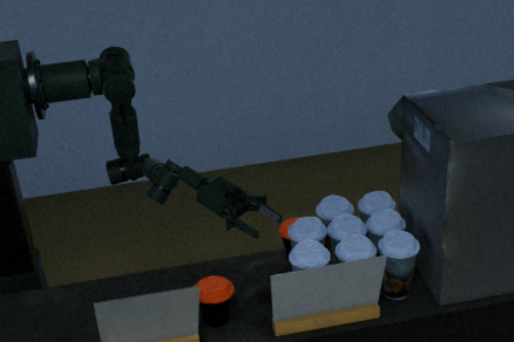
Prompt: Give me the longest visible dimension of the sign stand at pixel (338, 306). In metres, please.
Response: 0.25 meters

